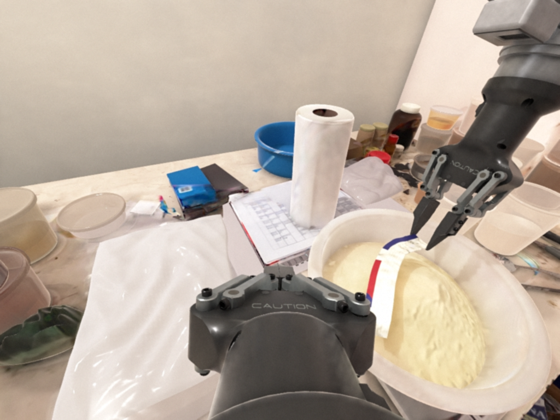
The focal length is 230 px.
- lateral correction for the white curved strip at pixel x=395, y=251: right
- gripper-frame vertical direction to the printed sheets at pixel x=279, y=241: down
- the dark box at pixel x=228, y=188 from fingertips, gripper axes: left 11.1cm, up 8.9cm and forward 35.2cm
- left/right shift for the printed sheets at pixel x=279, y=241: right 1.1cm
